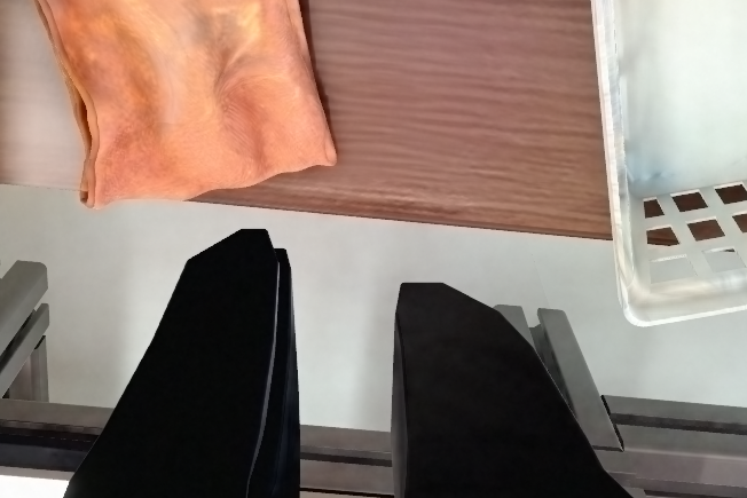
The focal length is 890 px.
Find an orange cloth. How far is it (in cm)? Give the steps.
Pixel: (193, 57)
Edges: (61, 75), (301, 17)
Size in the image = √((301 - 61)² + (75 - 17)²) = 247 px
Real size ≈ 8.7 cm
Depth = focal length · real size / size in the image = 890 · 8.7 / 247 = 31.3 cm
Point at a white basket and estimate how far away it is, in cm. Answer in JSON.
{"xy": [669, 95], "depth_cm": 34.1}
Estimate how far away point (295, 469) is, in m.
0.092
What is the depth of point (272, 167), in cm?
34.5
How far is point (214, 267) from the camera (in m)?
0.093
